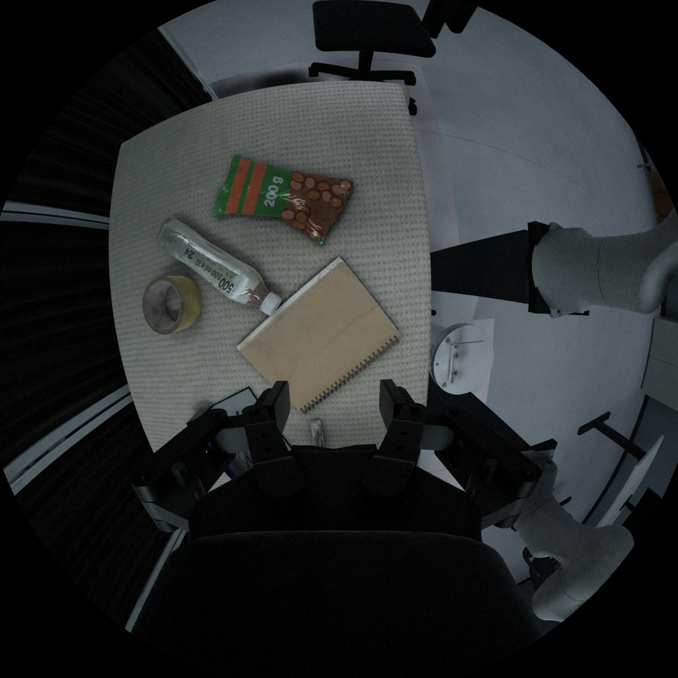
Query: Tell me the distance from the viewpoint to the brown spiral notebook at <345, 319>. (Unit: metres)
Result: 0.357
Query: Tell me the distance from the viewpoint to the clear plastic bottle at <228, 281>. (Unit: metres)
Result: 0.306
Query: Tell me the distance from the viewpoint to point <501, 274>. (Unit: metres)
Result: 0.435
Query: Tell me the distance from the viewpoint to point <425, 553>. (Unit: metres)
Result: 0.021
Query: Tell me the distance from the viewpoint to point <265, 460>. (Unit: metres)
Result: 0.066
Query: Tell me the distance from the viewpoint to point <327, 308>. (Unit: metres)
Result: 0.353
